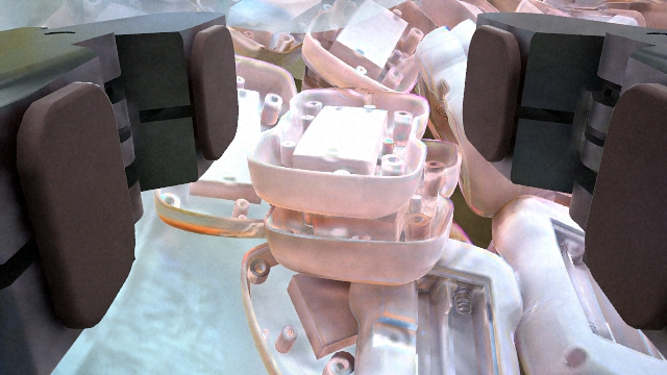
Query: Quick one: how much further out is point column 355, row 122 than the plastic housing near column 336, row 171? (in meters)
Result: 0.036 m
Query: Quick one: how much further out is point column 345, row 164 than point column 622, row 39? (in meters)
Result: 0.078 m
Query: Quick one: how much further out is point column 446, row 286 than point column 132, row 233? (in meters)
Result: 0.083 m
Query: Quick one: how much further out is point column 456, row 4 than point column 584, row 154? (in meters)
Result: 0.164 m
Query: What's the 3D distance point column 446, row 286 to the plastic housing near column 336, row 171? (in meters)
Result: 0.051 m
